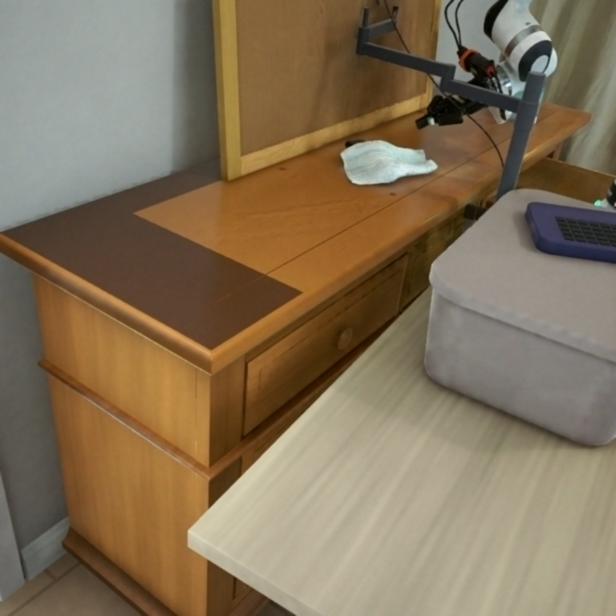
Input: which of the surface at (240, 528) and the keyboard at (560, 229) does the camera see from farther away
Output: the keyboard at (560, 229)
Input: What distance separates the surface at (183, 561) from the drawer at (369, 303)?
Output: approximately 0.62 metres
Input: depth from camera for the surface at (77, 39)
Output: approximately 1.12 metres
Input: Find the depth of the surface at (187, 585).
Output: approximately 1.31 metres
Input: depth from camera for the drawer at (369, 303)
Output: approximately 1.35 metres
